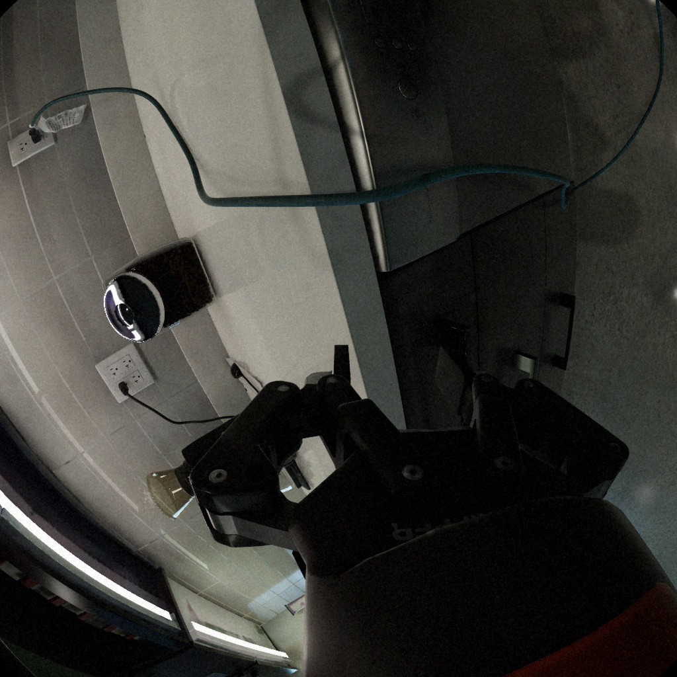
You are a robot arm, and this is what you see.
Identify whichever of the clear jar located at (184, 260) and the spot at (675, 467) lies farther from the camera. the spot at (675, 467)
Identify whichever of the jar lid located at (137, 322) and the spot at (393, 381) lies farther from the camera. the jar lid located at (137, 322)
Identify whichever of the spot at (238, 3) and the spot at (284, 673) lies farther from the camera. the spot at (284, 673)
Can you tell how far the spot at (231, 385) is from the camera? 83.3 centimetres
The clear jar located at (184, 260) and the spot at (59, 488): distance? 72.6 centimetres
